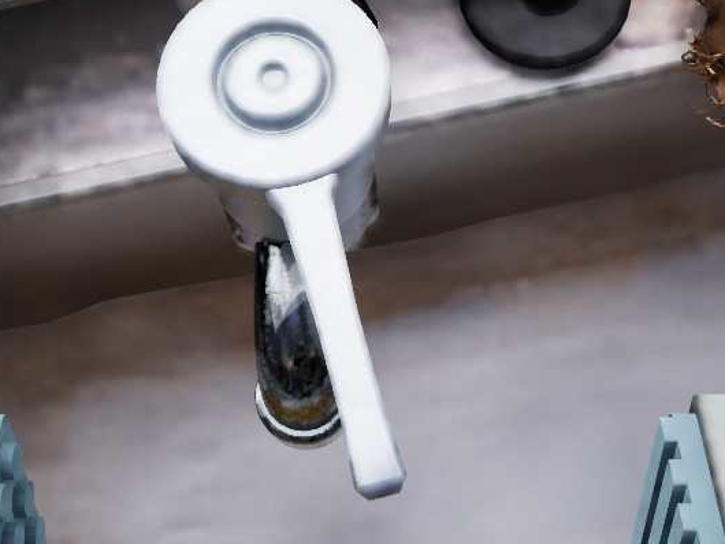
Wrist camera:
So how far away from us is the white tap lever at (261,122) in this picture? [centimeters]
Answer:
15.0 centimeters
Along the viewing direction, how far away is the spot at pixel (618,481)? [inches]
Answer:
16.4 inches
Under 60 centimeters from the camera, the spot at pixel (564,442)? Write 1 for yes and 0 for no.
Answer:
1
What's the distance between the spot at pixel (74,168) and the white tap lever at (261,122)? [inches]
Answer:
7.7 inches
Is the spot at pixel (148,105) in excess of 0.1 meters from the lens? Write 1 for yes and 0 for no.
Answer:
1
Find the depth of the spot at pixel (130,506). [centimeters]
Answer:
41.0 centimeters
